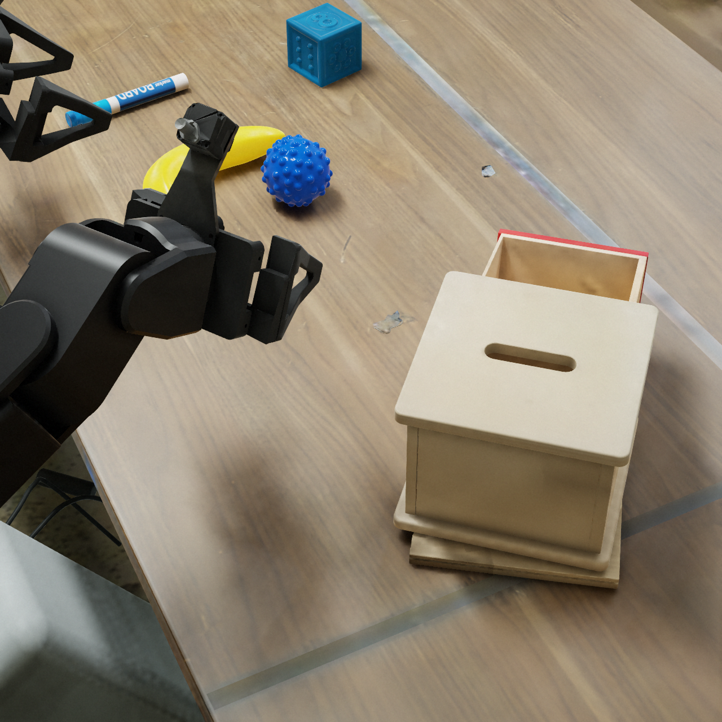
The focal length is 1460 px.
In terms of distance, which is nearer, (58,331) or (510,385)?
(58,331)

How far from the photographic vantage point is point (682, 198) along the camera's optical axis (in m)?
1.30

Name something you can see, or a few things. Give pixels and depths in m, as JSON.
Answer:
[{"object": "blue spiky ball", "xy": [283, 170], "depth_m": 1.250}, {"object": "wooden board", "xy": [459, 552], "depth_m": 0.980}, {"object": "blue block", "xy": [328, 54], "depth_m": 1.419}, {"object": "blue marker", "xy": [138, 97], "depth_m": 1.402}, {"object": "light wooden box", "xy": [540, 446], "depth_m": 0.903}]

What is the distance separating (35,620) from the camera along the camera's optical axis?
1459 millimetres

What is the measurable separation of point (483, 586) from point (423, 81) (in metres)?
0.64

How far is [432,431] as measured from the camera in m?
0.93

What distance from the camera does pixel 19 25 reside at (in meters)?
1.21

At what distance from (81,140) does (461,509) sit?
599 millimetres

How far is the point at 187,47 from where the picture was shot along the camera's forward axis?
1495mm

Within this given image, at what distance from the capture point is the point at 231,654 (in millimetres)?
932

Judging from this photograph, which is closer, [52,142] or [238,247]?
[238,247]

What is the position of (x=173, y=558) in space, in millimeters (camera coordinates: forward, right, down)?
(991, -128, 135)

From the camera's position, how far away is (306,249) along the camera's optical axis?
124.5 cm

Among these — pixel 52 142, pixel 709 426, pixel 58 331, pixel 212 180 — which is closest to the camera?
pixel 58 331

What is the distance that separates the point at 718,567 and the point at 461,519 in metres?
0.18

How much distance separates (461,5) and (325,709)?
2.942 feet

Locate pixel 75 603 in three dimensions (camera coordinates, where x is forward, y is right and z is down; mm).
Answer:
(1568, -308, 261)

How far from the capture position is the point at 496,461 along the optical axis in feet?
3.07
